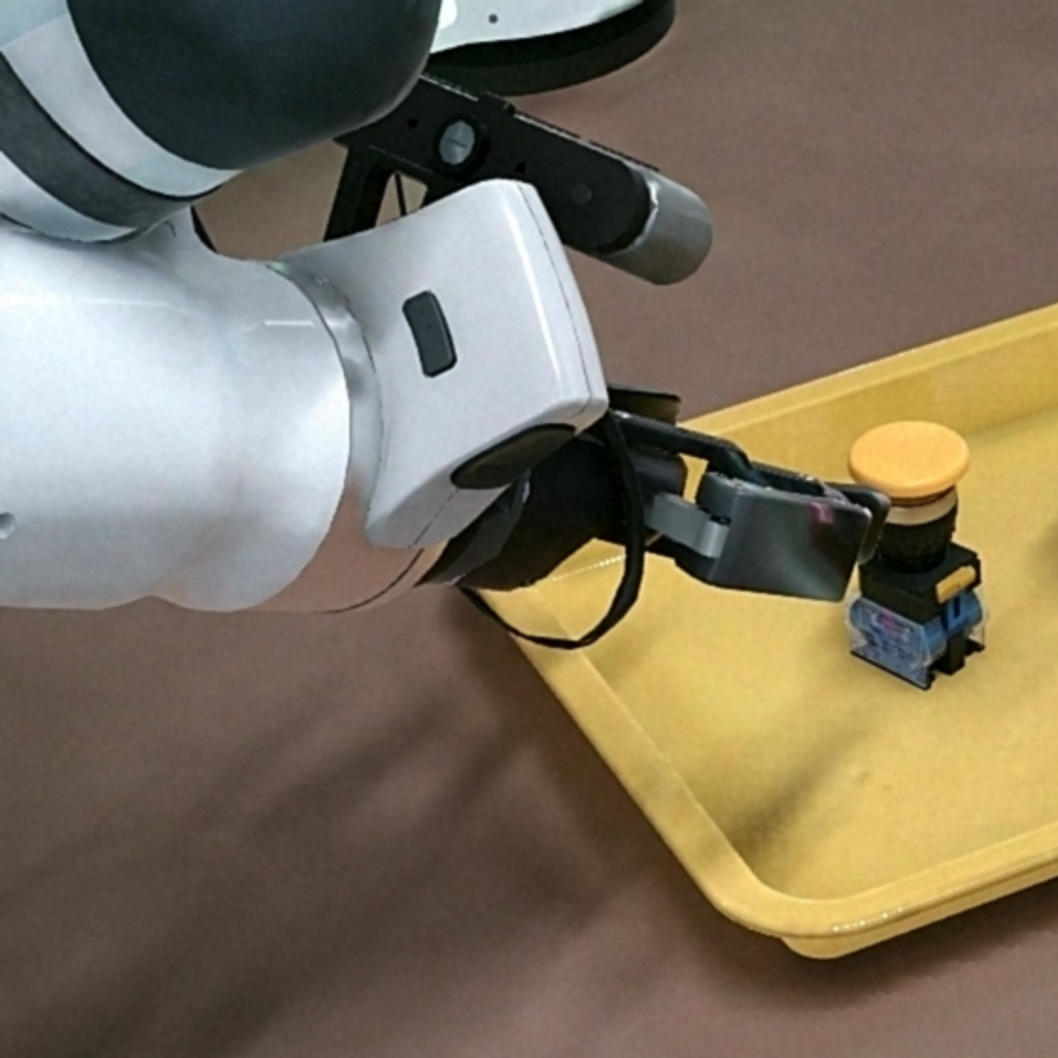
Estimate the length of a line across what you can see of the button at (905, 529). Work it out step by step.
True size ~ 8.7 cm
Opposite edges: (893, 423), (925, 691)
Size in pixels = sqrt((925 - 893)**2 + (691 - 423)**2) = 270 px
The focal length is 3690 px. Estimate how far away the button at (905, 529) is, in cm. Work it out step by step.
Distance = focal length * true size / size in pixels = 3690 * 8.7 / 270 = 118.9 cm
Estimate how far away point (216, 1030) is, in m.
1.081
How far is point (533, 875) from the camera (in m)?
1.127
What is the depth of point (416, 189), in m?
1.469
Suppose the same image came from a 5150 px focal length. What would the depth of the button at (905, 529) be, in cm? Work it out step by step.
Distance = focal length * true size / size in pixels = 5150 * 8.7 / 270 = 165.9 cm
